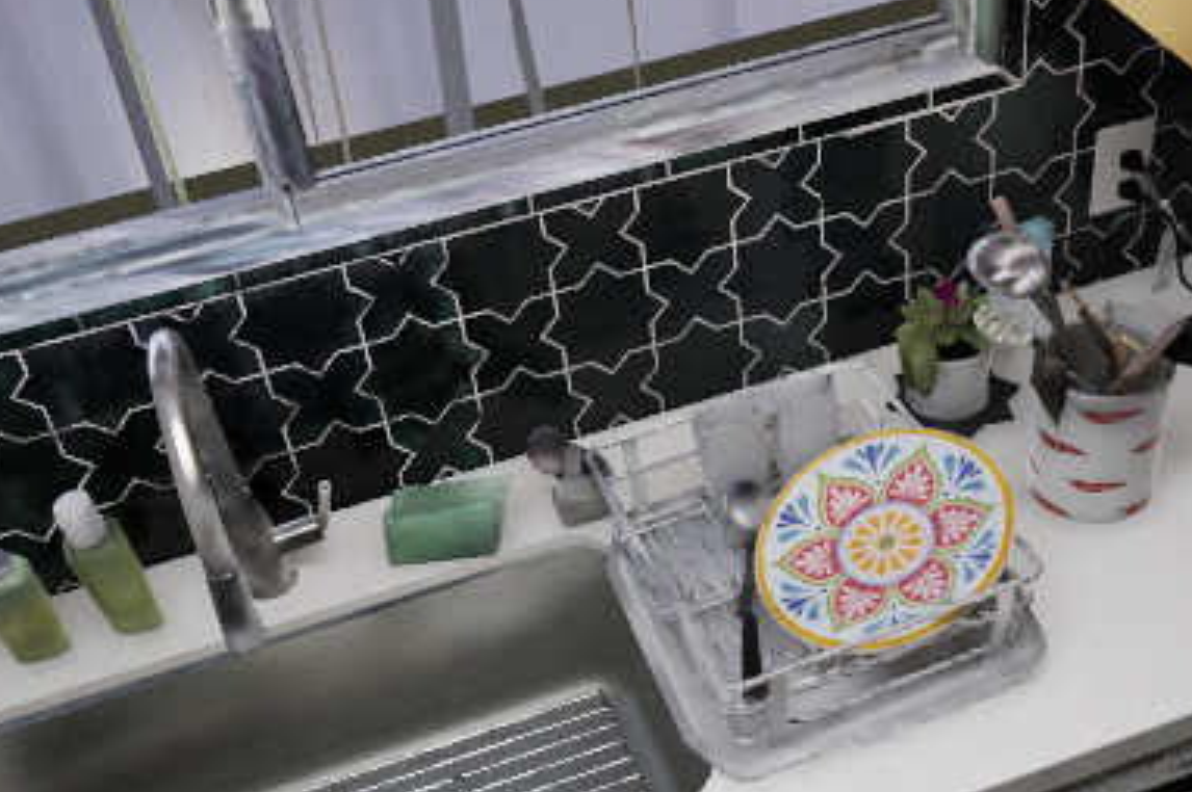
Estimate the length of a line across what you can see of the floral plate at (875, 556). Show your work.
Actual span ≈ 26.1 cm
Edge pixels: (755, 576), (1007, 481)
Apparent span = √((1007 − 755)² + (576 − 481)²) = 269 px
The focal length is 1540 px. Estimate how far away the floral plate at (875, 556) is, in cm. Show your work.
Distance from the camera = focal length × actual span / apparent span = 1540 × 26.1 / 269 = 149.4 cm
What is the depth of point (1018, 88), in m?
1.730
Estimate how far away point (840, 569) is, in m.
1.506
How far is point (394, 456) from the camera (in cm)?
173.8
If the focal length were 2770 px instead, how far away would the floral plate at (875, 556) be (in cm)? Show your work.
Distance from the camera = focal length × actual span / apparent span = 2770 × 26.1 / 269 = 268.8 cm
